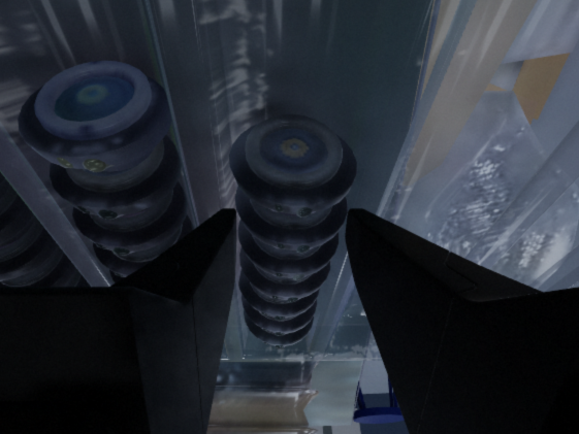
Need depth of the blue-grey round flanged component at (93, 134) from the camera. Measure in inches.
3.5 inches
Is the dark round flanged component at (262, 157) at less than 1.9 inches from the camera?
no
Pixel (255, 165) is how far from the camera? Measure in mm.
113 millimeters
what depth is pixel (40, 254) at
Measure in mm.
141 millimeters
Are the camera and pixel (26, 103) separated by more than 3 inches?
yes
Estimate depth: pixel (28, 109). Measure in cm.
9.6 centimeters
